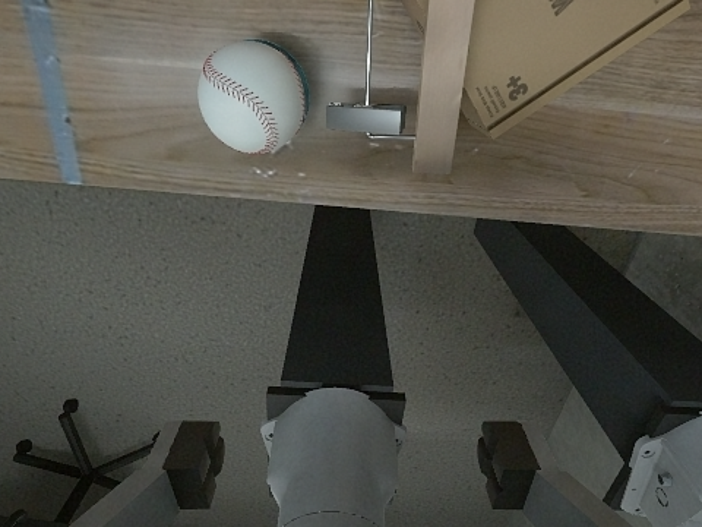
Query: Which lies at the greater depth: the wooden hanger at (436,54) or the spot at pixel (438,322)?
Result: The spot at pixel (438,322).
Query: Could you estimate how far the spot at pixel (231,189) is from the camera? (Unit: cm)
Result: 38.7 cm.
Query: How much is the distance from the spot at pixel (571,434) to the white ball at (243,114)? (Unit: cm)
Result: 184.4 cm.
Query: What's the distance to the white ball at (243,114) from the camera position? (Unit: cm)
Result: 25.9 cm.
Query: Who is nearer to the camera, the spot at pixel (612,13) or the spot at pixel (63,217)?
Result: The spot at pixel (612,13).
